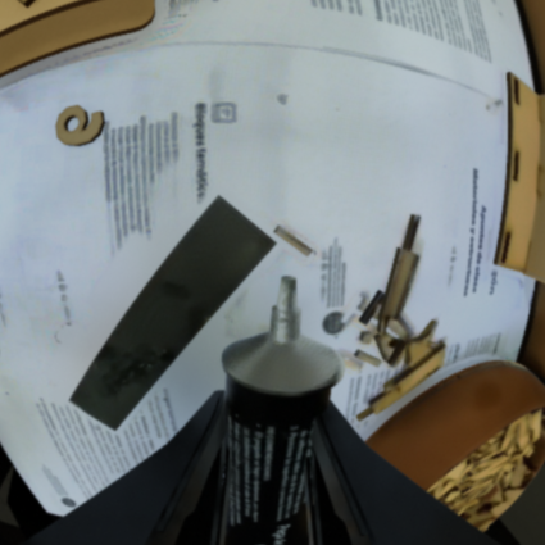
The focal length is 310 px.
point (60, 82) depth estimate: 73 mm.
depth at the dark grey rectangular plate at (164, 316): 98 mm.
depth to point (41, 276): 87 mm.
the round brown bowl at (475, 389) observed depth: 108 mm.
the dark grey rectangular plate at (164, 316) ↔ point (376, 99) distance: 105 mm.
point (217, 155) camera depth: 91 mm.
